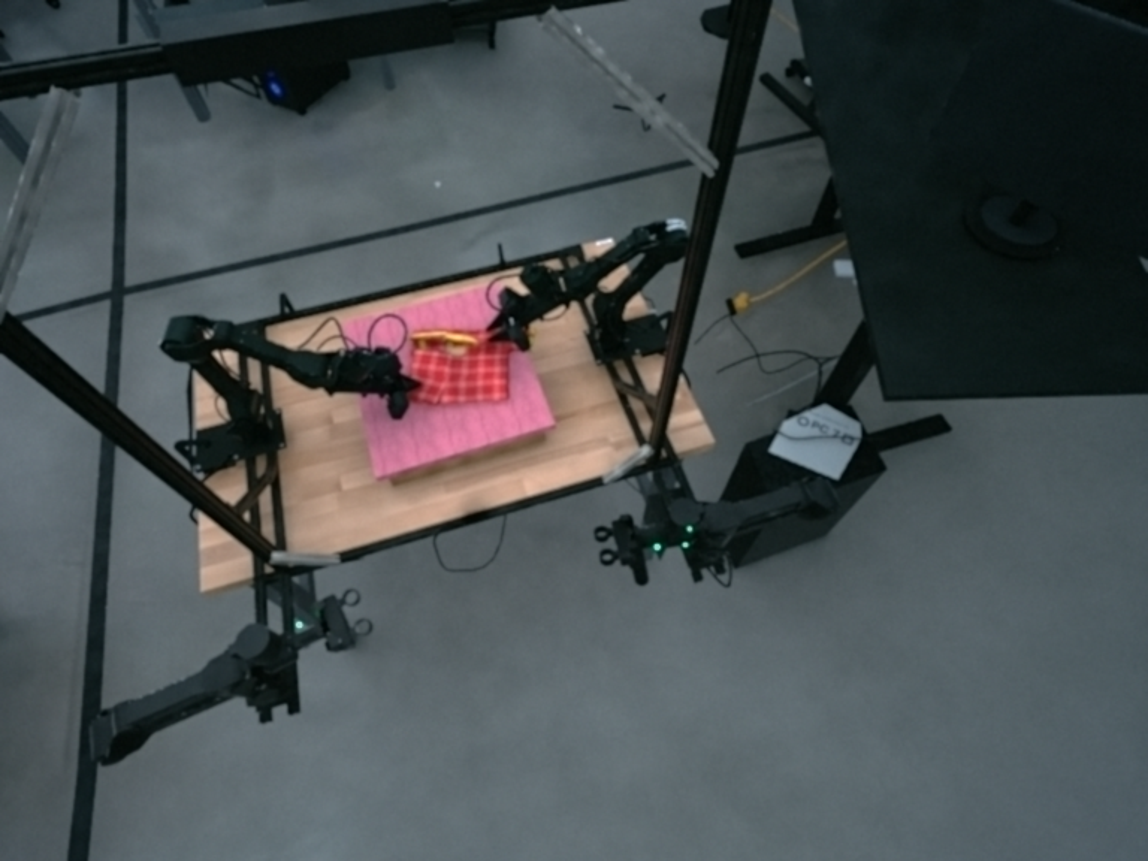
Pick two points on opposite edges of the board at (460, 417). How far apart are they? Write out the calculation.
Real span ≈ 42.4 cm
Edge pixels: (367, 443), (543, 394)
Span in the image = sqrt((543 - 367)^2 + (443 - 394)^2) = 183 px
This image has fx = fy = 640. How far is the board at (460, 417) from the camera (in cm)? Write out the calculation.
Depth = focal length * real span / span in the image = 640 * 42.4 / 183 = 148.3 cm
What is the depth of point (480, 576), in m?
2.321
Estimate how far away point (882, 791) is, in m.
1.973
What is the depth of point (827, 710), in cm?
209.0
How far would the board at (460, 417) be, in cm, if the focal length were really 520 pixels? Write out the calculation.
Depth = focal length * real span / span in the image = 520 * 42.4 / 183 = 120.5 cm
